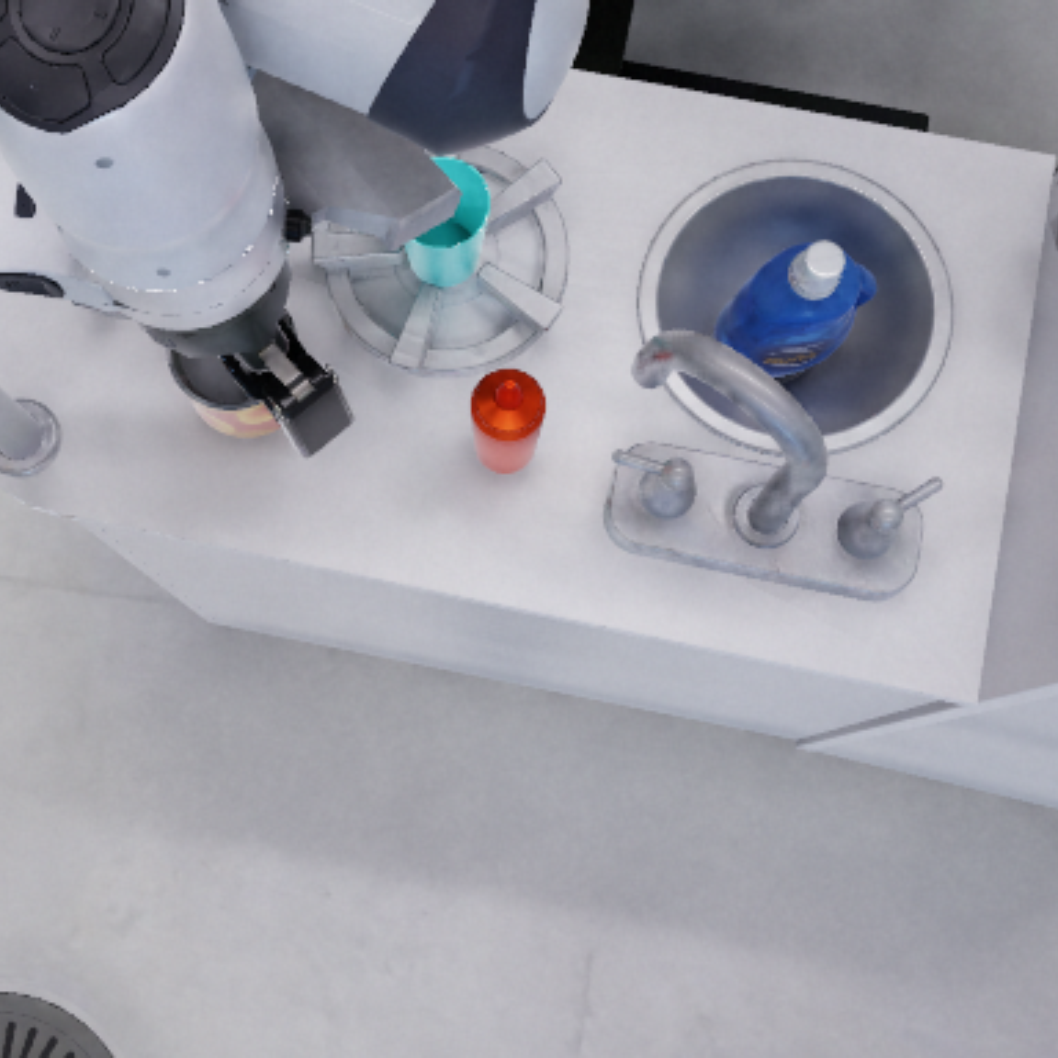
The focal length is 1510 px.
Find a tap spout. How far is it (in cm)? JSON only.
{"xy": [761, 387], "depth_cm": 62.6}
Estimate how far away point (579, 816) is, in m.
1.195
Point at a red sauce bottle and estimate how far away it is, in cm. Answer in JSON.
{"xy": [508, 406], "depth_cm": 70.3}
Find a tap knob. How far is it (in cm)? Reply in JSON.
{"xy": [673, 483], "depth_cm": 72.2}
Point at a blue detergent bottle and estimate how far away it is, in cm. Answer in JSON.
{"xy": [772, 334], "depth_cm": 78.6}
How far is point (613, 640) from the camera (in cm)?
85.9
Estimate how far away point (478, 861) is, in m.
1.191
